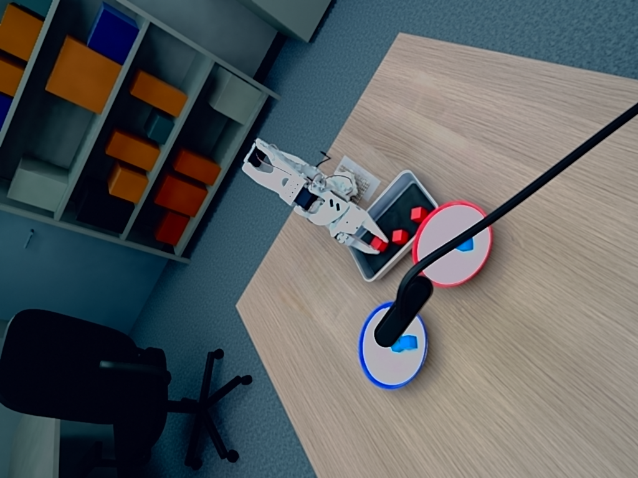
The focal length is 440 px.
* **the spot at (618, 218) depth value (cm):** 54.9
* **farther from camera (the spot at (354, 433) vs the spot at (417, 62)):** spot at (417, 62)
* **depth of the spot at (377, 123) (cm):** 96.7
* **the spot at (425, 442) range from camera (cm):** 65.2
* **range offset the spot at (253, 259) behind the spot at (617, 14) (cm):** 125.1
* **spatial distance the spot at (253, 259) to the spot at (617, 14) (cm):** 203.7
